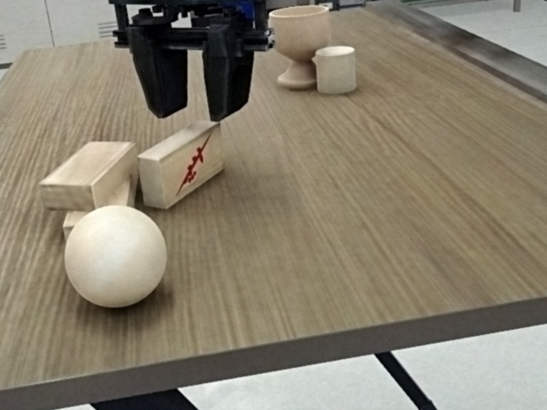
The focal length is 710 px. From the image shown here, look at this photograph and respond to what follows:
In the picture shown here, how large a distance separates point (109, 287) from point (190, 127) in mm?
155

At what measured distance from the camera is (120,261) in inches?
10.51

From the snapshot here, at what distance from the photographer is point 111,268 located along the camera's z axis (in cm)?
26.6

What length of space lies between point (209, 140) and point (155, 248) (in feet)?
0.443

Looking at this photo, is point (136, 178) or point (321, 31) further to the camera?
point (321, 31)

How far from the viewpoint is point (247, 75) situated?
38.2cm

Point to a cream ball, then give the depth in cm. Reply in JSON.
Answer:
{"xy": [112, 238], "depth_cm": 26.8}

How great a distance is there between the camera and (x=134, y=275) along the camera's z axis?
0.270 metres

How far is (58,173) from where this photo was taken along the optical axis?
0.356 meters

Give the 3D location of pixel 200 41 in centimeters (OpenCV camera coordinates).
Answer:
(-3.9, -8.7, 37.5)

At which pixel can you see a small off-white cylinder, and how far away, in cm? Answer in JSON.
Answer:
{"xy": [330, 78], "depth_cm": 53.7}

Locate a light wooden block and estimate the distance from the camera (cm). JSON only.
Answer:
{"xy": [184, 171], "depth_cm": 38.3}

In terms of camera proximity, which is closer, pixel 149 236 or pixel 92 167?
pixel 149 236

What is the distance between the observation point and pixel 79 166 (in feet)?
1.191

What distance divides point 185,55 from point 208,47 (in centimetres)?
4.6

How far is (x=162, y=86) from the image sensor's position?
392 millimetres

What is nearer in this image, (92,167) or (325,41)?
(92,167)

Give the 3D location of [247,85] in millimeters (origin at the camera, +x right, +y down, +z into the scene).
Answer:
(-14, -65, 385)

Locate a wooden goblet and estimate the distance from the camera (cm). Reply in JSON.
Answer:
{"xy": [314, 34], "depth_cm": 54.0}

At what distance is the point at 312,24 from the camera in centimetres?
53.7

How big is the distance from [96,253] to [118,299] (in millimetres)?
21
